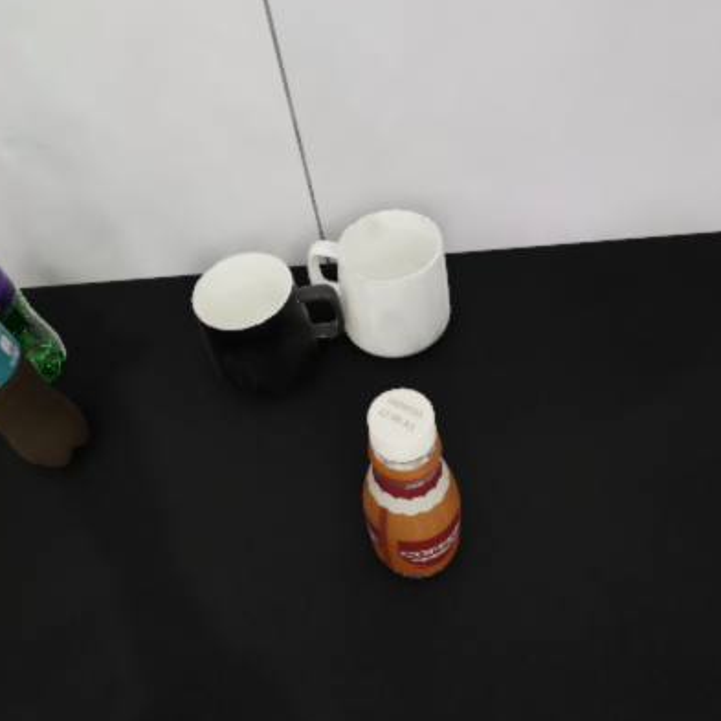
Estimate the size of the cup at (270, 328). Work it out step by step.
Real span ≈ 11.9 cm
Edge pixels: (204, 273), (313, 364)
Span in the image = √((313 − 204)² + (364 − 273)²) = 142 px
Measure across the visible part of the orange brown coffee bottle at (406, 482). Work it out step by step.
Real span ≈ 5.3 cm
Edge pixels: (365, 482), (456, 482)
Span in the image = 456 − 365 = 91 px
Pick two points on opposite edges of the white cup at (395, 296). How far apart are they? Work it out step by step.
Real span ≈ 12.1 cm
Edge pixels: (356, 220), (423, 349)
Span in the image = √((423 − 356)² + (349 − 220)²) = 145 px
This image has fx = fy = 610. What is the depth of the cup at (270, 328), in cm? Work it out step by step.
Distance = focal length × real span ÷ span in the image = 610 × 11.9 ÷ 142 = 51.1 cm
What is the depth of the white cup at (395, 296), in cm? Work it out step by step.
Distance = focal length × real span ÷ span in the image = 610 × 12.1 ÷ 145 = 50.9 cm
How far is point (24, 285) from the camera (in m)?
0.679
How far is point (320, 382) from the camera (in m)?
0.524
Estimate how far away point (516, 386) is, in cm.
48.4
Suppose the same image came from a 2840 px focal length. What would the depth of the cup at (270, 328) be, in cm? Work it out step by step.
Distance = focal length × real span ÷ span in the image = 2840 × 11.9 ÷ 142 = 238.0 cm
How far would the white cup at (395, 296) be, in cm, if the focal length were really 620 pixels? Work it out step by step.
Distance = focal length × real span ÷ span in the image = 620 × 12.1 ÷ 145 = 51.7 cm
